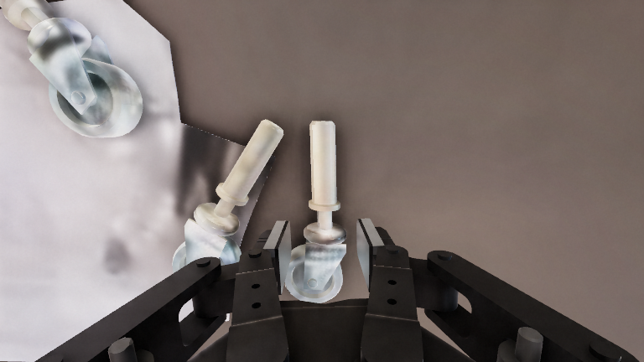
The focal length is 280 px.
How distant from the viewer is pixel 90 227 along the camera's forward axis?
18.0cm

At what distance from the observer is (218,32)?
0.154 meters

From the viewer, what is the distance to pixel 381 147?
16.9 centimetres

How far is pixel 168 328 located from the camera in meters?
0.084

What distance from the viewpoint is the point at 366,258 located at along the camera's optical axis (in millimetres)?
128

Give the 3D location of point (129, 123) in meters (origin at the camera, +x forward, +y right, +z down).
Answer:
(0.152, -0.104, -0.031)

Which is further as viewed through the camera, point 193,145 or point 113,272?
point 113,272

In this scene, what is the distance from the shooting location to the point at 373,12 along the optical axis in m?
0.149

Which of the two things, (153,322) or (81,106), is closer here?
(153,322)

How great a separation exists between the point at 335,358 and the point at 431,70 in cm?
14.9

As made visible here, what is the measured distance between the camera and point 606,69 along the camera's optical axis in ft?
0.502

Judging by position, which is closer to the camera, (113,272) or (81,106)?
(81,106)

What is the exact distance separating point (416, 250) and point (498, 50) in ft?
0.416

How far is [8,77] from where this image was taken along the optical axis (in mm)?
158

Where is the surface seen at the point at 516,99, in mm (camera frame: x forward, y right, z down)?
(159, 110, -46)

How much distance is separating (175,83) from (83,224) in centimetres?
11.1

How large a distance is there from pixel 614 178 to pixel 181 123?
0.262 metres
